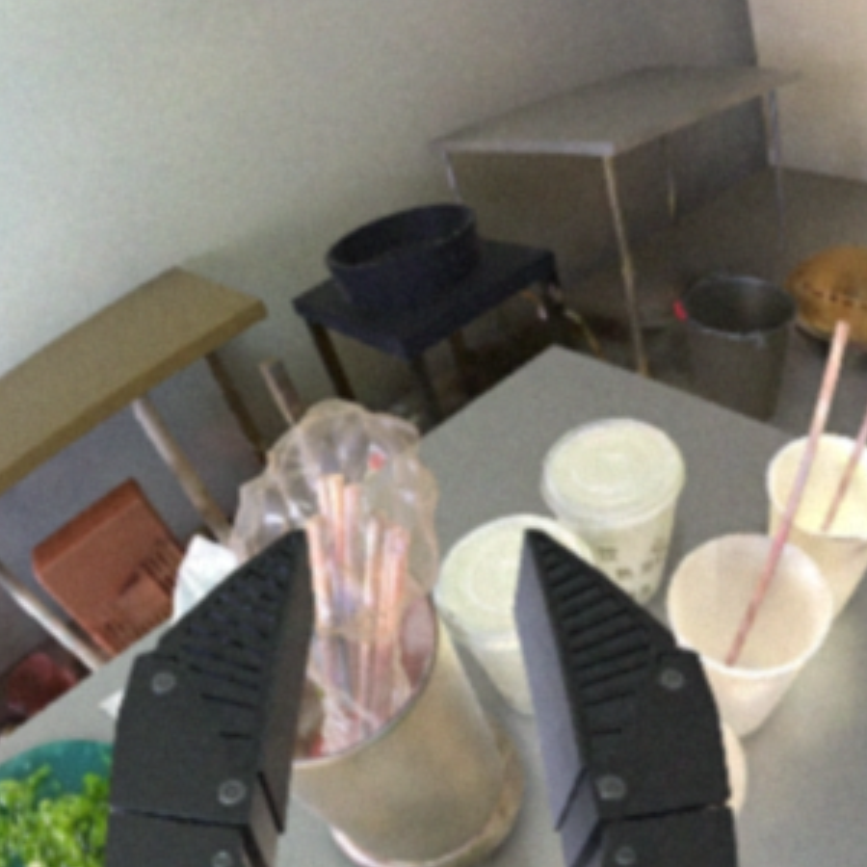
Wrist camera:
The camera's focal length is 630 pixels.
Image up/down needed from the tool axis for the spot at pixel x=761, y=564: down
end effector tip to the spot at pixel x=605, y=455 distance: 0.223m
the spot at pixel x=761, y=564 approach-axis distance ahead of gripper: 0.093m
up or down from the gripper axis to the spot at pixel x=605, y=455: down
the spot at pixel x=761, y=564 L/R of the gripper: right
